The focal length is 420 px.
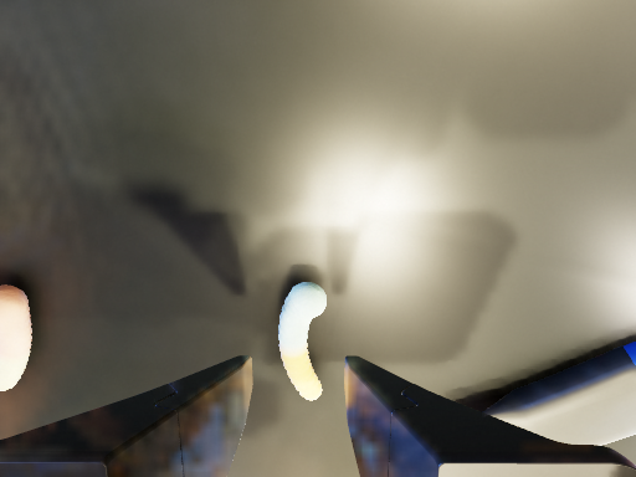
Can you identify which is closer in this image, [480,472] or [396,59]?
[480,472]

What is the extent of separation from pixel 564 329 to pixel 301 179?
4.33 inches

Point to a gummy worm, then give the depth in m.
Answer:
(295, 353), 0.143 m

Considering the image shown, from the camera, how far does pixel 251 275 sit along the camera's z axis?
136mm

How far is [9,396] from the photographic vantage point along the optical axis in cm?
17.3

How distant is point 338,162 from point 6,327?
0.12 meters

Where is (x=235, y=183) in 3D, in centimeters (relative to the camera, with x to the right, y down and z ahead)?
(-2.3, -1.5, 11.6)

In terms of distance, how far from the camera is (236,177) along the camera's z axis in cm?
11.5

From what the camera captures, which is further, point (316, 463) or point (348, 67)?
point (316, 463)

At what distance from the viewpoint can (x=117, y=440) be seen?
61 millimetres

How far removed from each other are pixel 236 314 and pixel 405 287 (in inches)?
2.28

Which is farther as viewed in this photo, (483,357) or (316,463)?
(316,463)

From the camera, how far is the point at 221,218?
123 mm

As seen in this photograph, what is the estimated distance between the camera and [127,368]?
6.41 inches

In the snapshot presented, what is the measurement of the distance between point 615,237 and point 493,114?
59 mm

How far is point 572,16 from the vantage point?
93mm

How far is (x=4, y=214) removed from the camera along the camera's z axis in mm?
122

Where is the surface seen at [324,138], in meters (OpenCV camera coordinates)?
(0.002, -0.026, 0.109)
